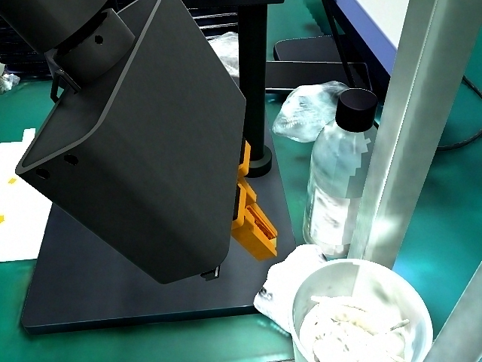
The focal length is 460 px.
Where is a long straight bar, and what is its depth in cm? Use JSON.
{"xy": [443, 63], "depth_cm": 26.6}
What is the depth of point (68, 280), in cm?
45.2
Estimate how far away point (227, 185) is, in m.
0.23
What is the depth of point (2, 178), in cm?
58.1
